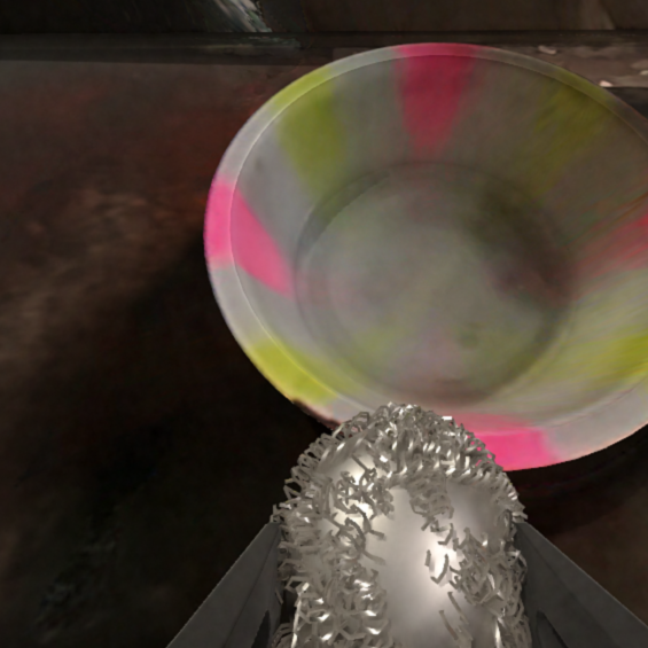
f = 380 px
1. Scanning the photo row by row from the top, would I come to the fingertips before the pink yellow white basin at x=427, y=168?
No.
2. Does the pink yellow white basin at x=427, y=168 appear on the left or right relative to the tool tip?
Right.
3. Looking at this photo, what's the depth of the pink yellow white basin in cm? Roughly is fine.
36 centimeters.
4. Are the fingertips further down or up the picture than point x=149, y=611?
Up.
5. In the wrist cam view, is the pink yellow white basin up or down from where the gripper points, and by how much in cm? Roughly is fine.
8 centimeters up.
